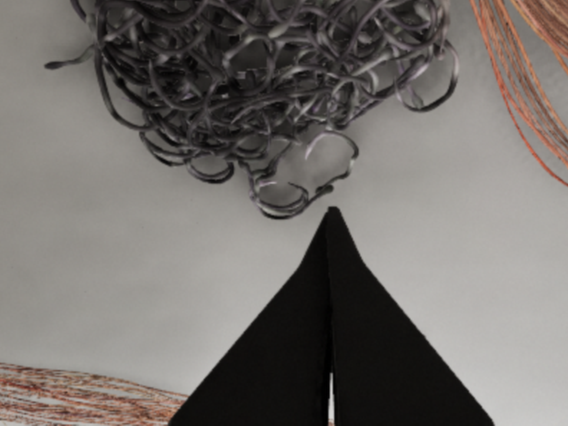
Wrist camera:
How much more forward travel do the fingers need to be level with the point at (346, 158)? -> Around 0.021 metres
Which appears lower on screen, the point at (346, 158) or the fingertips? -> The fingertips
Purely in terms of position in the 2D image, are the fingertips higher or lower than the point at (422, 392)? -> Higher
